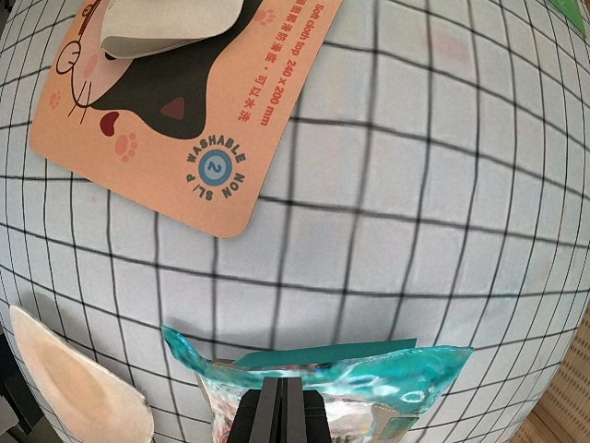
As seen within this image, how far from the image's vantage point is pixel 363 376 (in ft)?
0.377

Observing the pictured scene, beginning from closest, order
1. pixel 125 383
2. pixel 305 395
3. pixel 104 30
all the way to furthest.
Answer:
pixel 305 395, pixel 104 30, pixel 125 383

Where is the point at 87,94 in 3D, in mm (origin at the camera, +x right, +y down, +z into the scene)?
(-142, -87, 126)

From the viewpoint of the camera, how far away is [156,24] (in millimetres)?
98

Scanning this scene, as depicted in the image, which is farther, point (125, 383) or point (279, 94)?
point (125, 383)

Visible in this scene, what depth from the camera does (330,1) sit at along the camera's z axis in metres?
0.119

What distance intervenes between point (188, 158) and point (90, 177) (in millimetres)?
75

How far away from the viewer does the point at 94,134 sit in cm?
13.0

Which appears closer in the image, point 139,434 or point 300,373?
point 300,373

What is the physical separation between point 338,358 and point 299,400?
0.248 feet

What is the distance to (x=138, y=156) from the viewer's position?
13.3 centimetres

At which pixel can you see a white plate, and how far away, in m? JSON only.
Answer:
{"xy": [84, 410], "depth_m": 0.172}

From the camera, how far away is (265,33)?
0.123 metres

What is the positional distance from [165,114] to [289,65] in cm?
7.5

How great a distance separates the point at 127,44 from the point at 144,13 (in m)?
0.022

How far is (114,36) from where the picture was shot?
0.098 meters

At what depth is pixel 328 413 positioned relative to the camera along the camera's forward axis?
11.5 centimetres

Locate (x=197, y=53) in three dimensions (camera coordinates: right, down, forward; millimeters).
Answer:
(-56, -97, 124)
